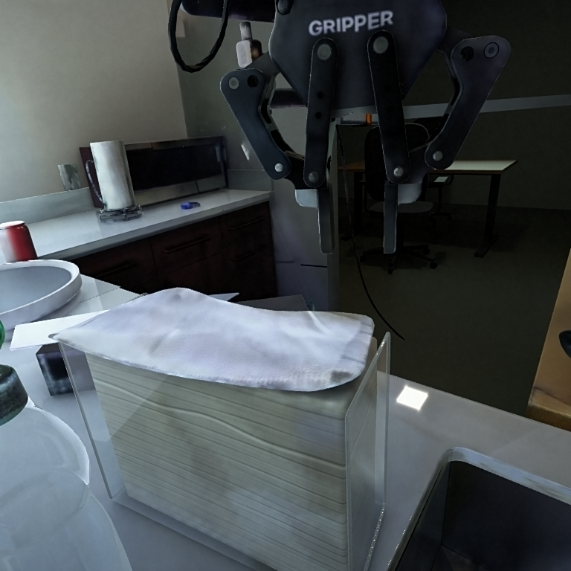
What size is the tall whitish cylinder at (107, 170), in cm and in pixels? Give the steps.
Actual size: about 25.0 cm
Opposite edges: (102, 142), (115, 209)
Apparent size = sqrt((115 - 102)^2 + (209 - 142)^2) = 68 px
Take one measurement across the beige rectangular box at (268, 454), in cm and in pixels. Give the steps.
Actual size: about 25.0 cm
Opposite edges: (96, 460), (387, 450)
Apparent size = sqrt((387 - 96)^2 + (460 - 450)^2) = 291 px
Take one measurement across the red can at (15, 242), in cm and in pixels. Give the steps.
Actual size: about 9.7 cm
Opposite edges: (9, 222), (22, 261)
Apparent size = sqrt((22 - 9)^2 + (261 - 222)^2) = 41 px
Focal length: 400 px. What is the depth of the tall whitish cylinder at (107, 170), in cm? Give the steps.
Depth = focal length * actual size / apparent size = 400 * 25.0 / 68 = 147.1 cm
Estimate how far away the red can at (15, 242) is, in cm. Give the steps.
Depth = focal length * actual size / apparent size = 400 * 9.7 / 41 = 94.6 cm
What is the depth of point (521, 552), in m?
0.408
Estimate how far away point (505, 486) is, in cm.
39.3
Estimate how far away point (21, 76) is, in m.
1.570
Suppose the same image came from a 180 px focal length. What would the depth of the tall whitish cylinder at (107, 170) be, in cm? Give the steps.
Depth = focal length * actual size / apparent size = 180 * 25.0 / 68 = 66.2 cm
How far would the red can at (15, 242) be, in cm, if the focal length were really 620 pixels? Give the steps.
Depth = focal length * actual size / apparent size = 620 * 9.7 / 41 = 146.7 cm
